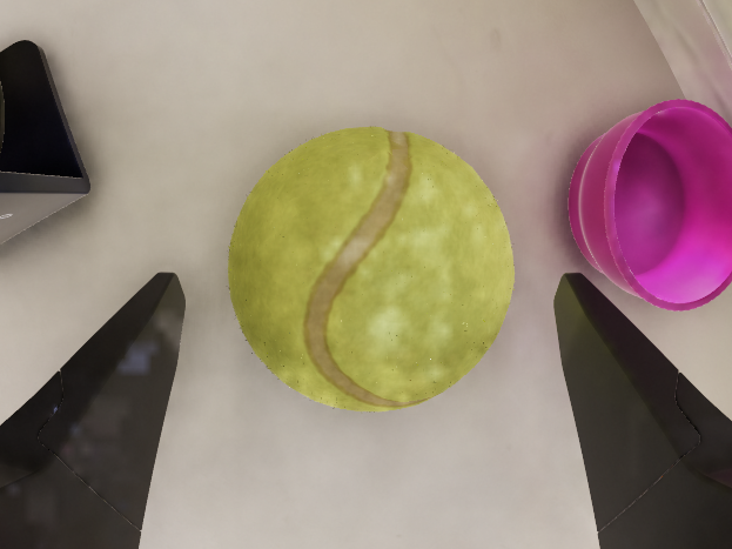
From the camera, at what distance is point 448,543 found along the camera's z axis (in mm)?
164

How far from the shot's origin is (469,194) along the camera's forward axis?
0.308 ft

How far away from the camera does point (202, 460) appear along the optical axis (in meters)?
0.150

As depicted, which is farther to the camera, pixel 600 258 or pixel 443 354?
pixel 600 258

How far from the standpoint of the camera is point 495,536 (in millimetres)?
166

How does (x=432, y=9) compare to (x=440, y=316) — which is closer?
(x=440, y=316)

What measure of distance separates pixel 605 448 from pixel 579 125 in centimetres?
10.3

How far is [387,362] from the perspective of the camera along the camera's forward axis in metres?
0.089

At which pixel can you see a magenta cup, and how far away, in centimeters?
(685,176), 14.6 centimeters

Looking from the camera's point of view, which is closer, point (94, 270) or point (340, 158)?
point (340, 158)

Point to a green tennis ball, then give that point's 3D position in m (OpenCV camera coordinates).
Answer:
(335, 314), at (-0.005, 0.007, 0.086)

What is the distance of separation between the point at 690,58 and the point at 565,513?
6.55 inches

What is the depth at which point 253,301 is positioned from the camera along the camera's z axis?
94 millimetres

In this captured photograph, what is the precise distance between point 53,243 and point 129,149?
3.7 cm

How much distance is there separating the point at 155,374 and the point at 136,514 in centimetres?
3.0

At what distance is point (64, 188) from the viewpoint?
114 mm

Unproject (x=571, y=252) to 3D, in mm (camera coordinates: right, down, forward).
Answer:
(65, -6, 154)

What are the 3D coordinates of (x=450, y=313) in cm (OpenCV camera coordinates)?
(1.5, 0.7, 8.8)

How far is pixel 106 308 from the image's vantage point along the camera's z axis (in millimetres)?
140
